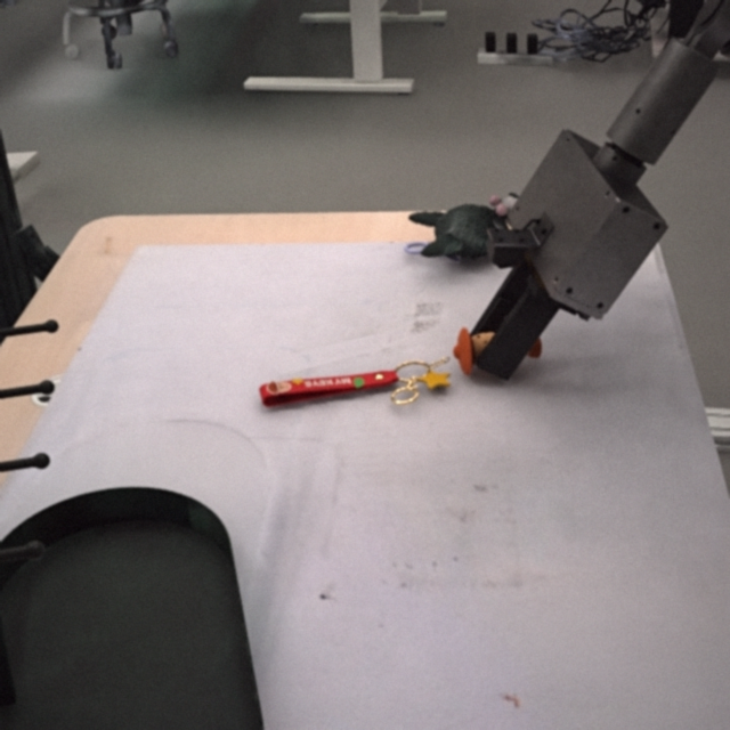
- Looking at this photo, what's the depth of the cowboy keychain at pixel 327,384? Use a full sentence.
- Measured from the camera, the cowboy keychain at pixel 327,384 is 35.4 inches away.
- Distance from camera to the spot at 215,257: does it exceed 90 inches?
- nope
- Please give distance of the spot at 321,365 from the cowboy keychain at pixel 327,384. Use a full sentence.
- The distance separating the spot at 321,365 and the cowboy keychain at pixel 327,384 is roughly 1.9 inches.
- Guess how far the spot at 429,250 is from the lens. Tell me briefly.
- The depth of the spot at 429,250 is 40.9 inches.
- What's the camera's distance to the spot at 297,240? Use a full sentence.
- The z-distance from the camera to the spot at 297,240 is 46.9 inches.
- Find the depth of the spot at 192,329. Use a full sentence.
- In camera coordinates, the spot at 192,329 has a depth of 39.6 inches.
- Give me the range from the camera to the spot at 321,365. Use a full sentence.
- Seen from the camera, the spot at 321,365 lies at a depth of 37.2 inches.
- Tell me how far into the scene the spot at 678,622 sits, measured from the camera. Use a full sentence.
- The photo places the spot at 678,622 at a depth of 26.8 inches.
